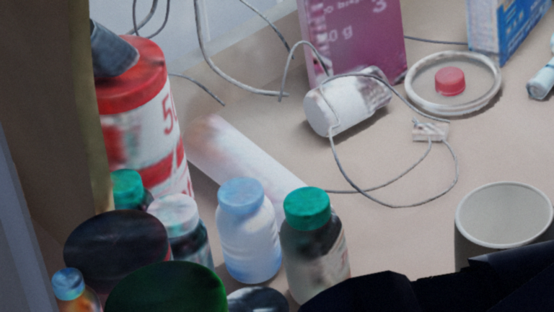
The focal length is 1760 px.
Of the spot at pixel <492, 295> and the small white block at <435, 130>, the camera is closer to the spot at pixel <492, 295>.
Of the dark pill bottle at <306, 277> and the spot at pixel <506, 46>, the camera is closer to the dark pill bottle at <306, 277>.
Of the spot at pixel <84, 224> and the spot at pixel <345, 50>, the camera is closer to the spot at pixel <84, 224>.
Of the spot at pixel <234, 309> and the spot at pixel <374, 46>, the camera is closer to the spot at pixel <234, 309>.
